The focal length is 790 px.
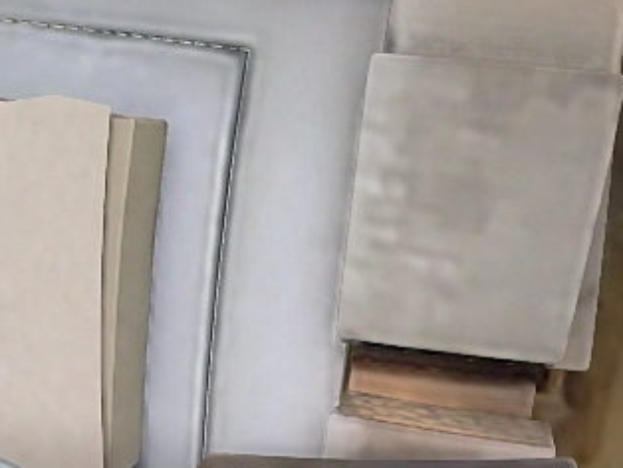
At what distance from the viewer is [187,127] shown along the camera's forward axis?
6.86 inches

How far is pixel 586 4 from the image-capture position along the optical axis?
14.8 cm

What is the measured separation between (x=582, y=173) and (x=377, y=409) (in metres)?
0.07

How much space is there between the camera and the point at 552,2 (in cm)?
15.0

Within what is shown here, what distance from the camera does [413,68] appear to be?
142 millimetres

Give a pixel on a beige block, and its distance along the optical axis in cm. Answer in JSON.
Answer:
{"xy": [129, 294], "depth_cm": 16.9}

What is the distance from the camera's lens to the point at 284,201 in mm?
171

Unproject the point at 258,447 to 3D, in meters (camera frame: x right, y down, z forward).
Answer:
(-0.013, 0.049, 0.179)

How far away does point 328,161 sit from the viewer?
0.17 meters

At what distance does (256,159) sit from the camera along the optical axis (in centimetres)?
17.1

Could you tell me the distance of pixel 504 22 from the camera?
6.03 inches

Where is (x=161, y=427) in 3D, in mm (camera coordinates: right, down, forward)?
(-36, 46, 184)
